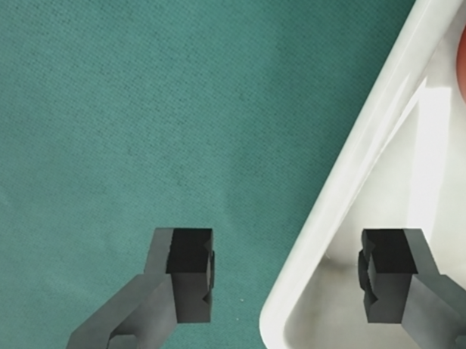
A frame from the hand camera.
Q1. Test item: indicate whether the spot at (425,189) is located left or right of the gripper.
A1. It's right for the spot at (425,189).

Q2. is the spot at (439,167) more right than the gripper fingers
True or false?
A2. true

Q3. What lateral offset separates the spot at (246,304) from the gripper's fingertips?
A3. 0.013 metres left or so.

Q4. How far away along the pointing direction is the spot at (425,189) from the gripper fingertips?
A4. About 0.064 metres, forward only.

Q5. Distance the end effector must still advance to draw level with the spot at (439,167)?
A5. Around 0.064 metres to go.

Q6. Is the gripper going to be short of the spot at (246,304) even after moving 0.035 metres in the direction it points? True or false?
A6. true

